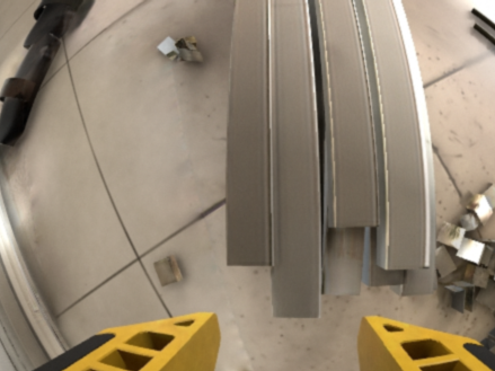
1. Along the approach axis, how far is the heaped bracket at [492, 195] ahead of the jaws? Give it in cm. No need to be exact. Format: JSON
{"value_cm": 16}
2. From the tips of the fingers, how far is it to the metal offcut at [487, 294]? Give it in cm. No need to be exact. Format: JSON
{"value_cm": 25}
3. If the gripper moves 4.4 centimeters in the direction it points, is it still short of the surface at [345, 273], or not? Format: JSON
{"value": true}
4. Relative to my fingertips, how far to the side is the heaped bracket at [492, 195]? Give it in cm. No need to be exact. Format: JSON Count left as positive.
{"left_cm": -20}
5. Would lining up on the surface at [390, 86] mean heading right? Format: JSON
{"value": true}
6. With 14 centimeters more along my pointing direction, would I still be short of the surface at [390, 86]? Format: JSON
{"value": false}
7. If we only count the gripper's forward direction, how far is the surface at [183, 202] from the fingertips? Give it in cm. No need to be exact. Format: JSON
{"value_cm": 16}
